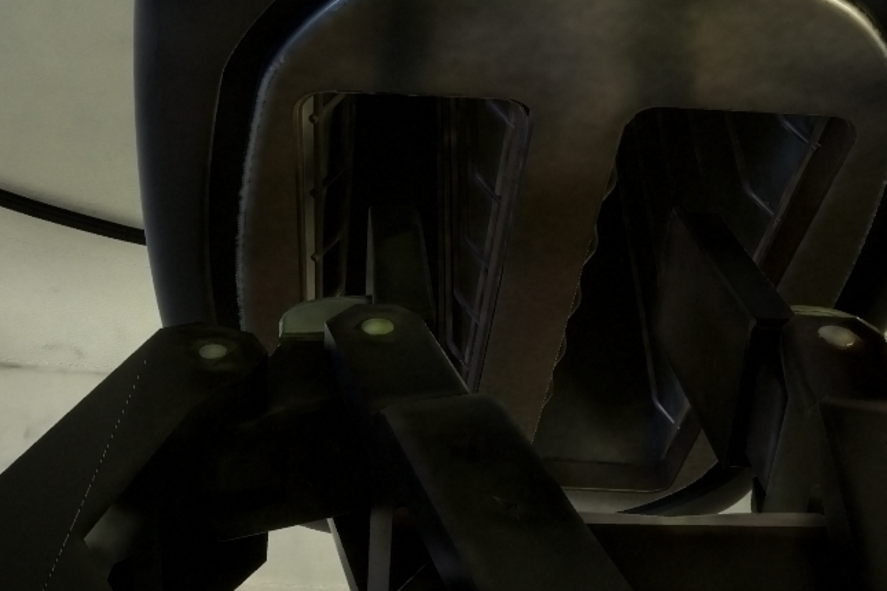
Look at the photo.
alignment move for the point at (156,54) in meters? 0.06 metres to the left and 0.03 metres up, then it's aligned.
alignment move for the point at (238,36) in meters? 0.05 metres to the left and 0.04 metres up, then it's aligned.
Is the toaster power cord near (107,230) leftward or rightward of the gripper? left
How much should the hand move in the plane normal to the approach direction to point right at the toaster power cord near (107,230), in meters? Aligning the claw with the toaster power cord near (107,230) in the gripper's own frame takes 0.14 metres to the left and 0.12 metres down.
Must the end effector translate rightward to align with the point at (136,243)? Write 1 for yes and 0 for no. 0
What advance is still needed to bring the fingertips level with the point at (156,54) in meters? Around 0.01 metres to go.
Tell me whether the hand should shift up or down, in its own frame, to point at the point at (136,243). In the tool frame, the vertical direction toward the point at (136,243) is down.
